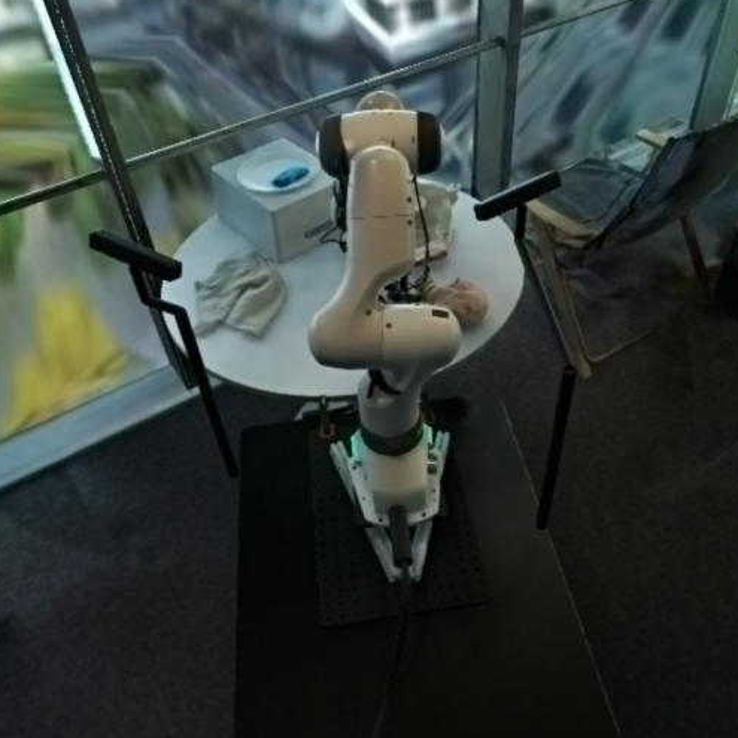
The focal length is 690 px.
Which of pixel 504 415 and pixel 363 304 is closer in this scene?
pixel 363 304

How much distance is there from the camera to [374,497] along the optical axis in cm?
126.9

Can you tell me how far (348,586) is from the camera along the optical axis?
4.190 ft

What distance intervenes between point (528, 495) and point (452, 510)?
0.526 feet

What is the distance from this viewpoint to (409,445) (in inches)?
49.65

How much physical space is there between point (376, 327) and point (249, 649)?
1.995 feet

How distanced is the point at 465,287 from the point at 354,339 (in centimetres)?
69.5

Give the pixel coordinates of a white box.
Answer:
(269,221)

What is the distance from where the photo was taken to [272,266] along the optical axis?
189.8 centimetres

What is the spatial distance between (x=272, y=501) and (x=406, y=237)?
648mm

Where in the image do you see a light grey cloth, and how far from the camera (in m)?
(255, 289), 1.823 m

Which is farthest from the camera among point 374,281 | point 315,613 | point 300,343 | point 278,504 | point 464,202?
point 464,202

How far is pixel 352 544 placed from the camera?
133.8cm

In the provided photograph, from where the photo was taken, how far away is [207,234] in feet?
6.863

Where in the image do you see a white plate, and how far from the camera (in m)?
[266, 170], 2.011 m

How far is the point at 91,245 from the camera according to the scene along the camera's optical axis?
1146 mm

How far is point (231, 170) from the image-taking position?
2.030 metres

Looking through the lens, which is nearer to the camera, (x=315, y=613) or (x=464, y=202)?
(x=315, y=613)

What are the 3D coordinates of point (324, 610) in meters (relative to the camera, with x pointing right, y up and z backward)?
(-0.080, -0.432, -1.248)

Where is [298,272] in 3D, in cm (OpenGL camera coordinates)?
(-19.5, 27.0, -192.7)
